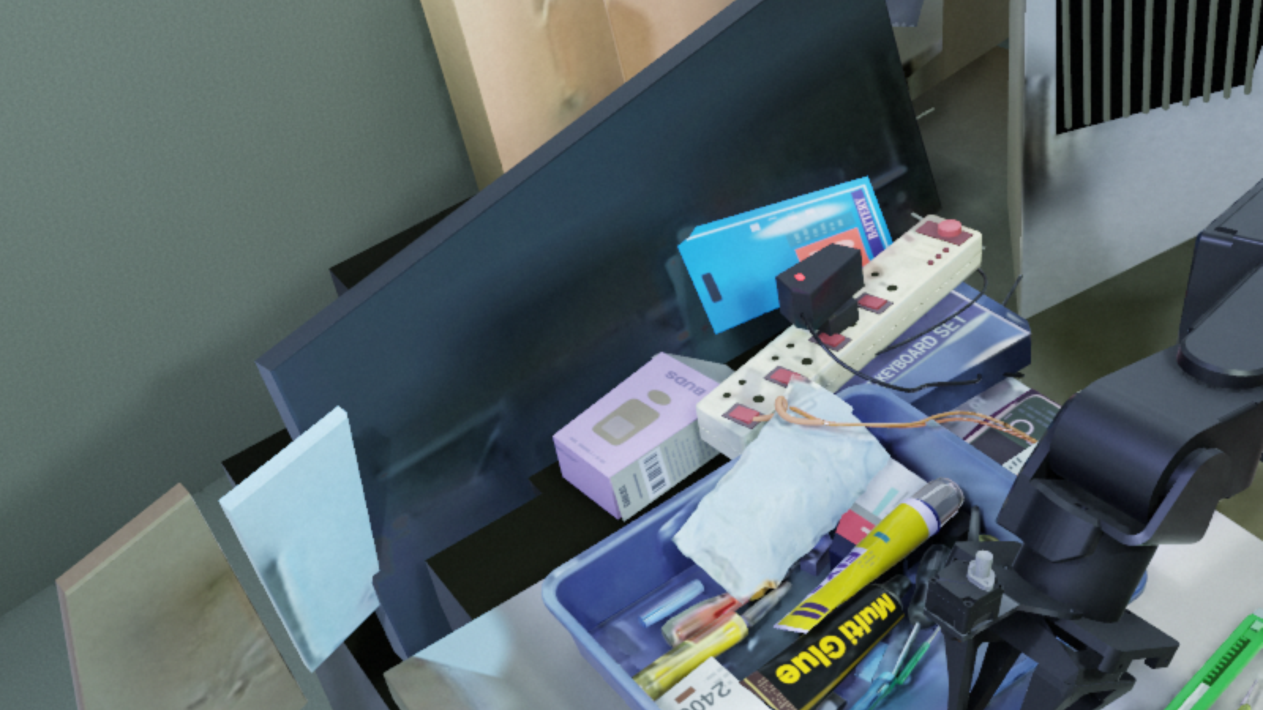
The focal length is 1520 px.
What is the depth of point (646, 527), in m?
1.032
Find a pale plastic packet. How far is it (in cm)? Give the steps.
Pixel: (793, 499)
Edges: (739, 460), (825, 534)
Apparent size = sqrt((825 - 739)^2 + (534 - 460)^2) = 113 px
Actual size: about 7.7 cm
Depth = focal length * actual size / apparent size = 1520 * 7.7 / 113 = 103.6 cm
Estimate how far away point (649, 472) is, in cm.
111.5
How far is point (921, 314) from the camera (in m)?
1.166
